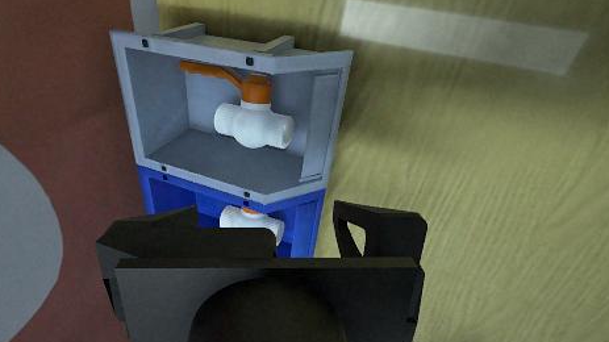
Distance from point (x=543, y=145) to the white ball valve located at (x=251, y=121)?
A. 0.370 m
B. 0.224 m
B
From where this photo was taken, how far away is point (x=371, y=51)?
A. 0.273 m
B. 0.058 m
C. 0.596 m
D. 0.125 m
A
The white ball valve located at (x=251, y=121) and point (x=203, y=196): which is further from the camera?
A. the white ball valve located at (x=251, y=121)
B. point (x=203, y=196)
B
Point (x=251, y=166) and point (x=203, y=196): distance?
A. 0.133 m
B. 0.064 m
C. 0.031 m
A
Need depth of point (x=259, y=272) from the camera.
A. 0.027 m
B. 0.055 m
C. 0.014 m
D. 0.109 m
D
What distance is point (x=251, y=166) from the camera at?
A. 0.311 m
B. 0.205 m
A
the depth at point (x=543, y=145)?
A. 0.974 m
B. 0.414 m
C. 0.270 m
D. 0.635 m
C
